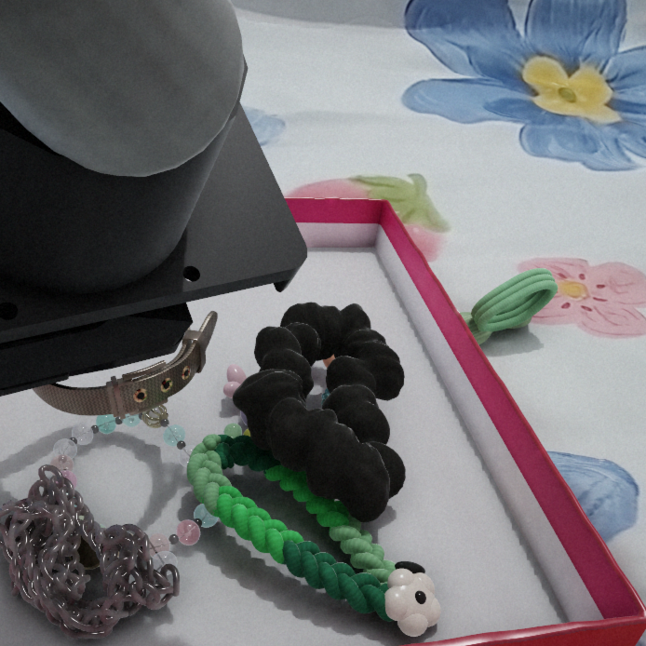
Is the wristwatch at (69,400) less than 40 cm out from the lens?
Yes.
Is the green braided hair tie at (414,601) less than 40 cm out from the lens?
Yes.
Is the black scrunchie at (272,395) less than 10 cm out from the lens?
No.
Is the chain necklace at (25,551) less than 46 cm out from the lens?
Yes.
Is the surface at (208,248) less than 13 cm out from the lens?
No.
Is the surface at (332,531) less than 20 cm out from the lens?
No.
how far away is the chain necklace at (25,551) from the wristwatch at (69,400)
Roughly 4.6 cm.
